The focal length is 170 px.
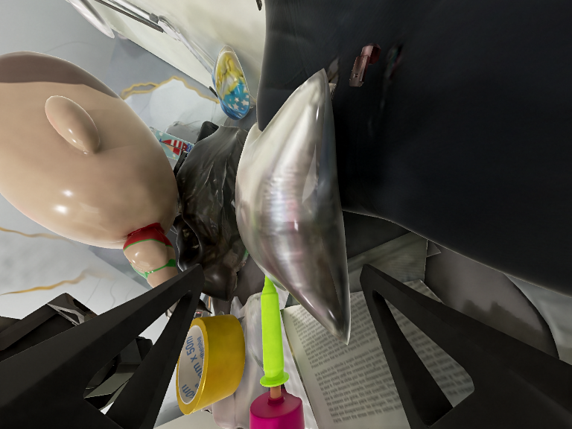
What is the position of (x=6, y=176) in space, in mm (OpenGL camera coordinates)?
(-337, 45, -201)

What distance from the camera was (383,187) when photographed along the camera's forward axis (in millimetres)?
86

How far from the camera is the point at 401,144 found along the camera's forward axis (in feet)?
0.22

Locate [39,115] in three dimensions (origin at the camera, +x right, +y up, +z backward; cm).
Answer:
(-32.0, 12.9, -21.6)

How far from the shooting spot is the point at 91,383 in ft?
1.16

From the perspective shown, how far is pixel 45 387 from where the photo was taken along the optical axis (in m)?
0.04

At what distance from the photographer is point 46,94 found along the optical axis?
0.758 feet

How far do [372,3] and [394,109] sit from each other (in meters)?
0.05

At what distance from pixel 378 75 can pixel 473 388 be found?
167 mm

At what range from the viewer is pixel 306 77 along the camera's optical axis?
0.357 feet

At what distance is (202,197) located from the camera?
371 mm

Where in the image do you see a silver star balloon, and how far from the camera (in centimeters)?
(298, 207), 10.3 centimeters

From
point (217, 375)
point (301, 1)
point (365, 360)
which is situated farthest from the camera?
point (217, 375)

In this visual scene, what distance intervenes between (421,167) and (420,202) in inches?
0.69

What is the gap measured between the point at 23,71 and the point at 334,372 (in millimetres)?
530

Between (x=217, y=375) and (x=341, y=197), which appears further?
(x=217, y=375)

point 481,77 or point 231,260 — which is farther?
point 231,260

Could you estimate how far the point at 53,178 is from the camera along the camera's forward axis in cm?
20.4
